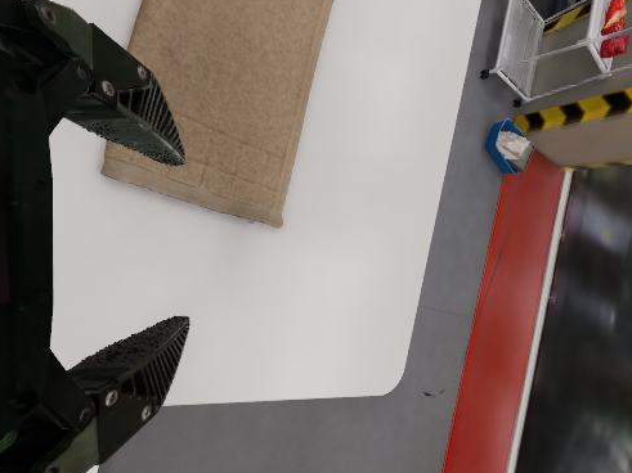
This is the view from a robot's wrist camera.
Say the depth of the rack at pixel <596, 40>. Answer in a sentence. The distance from the camera to the rack at pixel <596, 40> comes out to 54.2 inches.
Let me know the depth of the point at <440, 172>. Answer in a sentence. From the viewpoint of this photo, the point at <440, 172> is 18.1 inches away.
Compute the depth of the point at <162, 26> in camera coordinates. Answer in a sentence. The camera sees the point at <162, 26> at a depth of 10.2 inches.
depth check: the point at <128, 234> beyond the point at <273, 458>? nope
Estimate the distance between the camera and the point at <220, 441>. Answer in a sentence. The distance between the lens and the point at <220, 441> is 44.3 inches.
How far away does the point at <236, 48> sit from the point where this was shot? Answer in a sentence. Along the camera's viewing axis, the point at <236, 48> is 11.5 inches out.
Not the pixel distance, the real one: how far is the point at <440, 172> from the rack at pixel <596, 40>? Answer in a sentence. The vector from the point at <440, 172> to the rack at pixel <596, 40> has a length of 63.8 inches.
